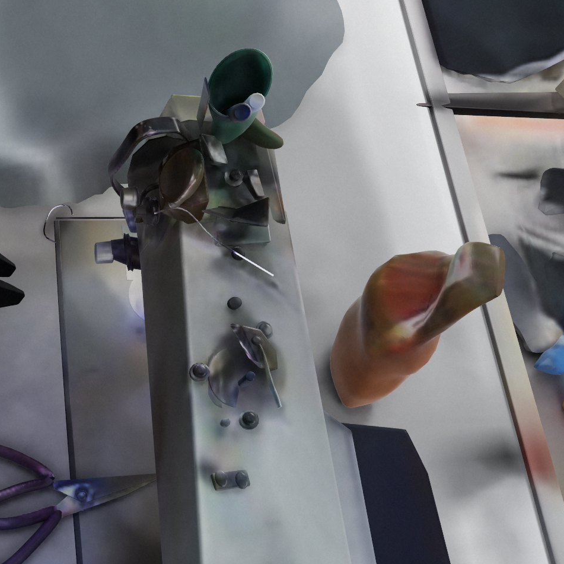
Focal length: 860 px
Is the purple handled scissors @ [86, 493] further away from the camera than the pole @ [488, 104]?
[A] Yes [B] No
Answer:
[B] No
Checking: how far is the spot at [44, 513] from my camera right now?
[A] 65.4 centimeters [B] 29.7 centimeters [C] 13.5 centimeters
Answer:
[A] 65.4 centimeters
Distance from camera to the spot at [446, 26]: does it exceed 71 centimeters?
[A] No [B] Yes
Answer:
[B] Yes
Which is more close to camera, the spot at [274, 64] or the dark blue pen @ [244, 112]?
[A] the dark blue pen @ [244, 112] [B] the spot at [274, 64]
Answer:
[A] the dark blue pen @ [244, 112]
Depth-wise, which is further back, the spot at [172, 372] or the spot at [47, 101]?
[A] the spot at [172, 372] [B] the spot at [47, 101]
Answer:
[B] the spot at [47, 101]
